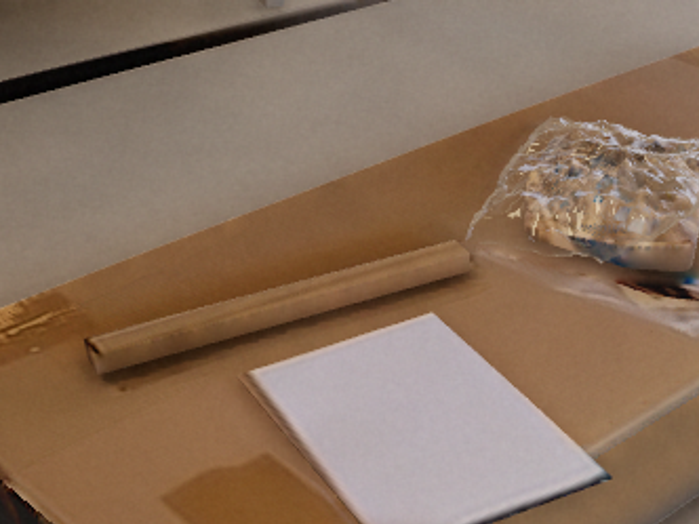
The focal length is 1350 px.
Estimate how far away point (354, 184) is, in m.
0.819
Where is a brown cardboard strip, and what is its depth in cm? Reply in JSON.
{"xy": [337, 293], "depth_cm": 70.1}
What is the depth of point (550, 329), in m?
0.700
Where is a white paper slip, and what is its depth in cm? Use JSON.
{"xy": [426, 421], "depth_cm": 62.7}
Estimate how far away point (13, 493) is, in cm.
58.9
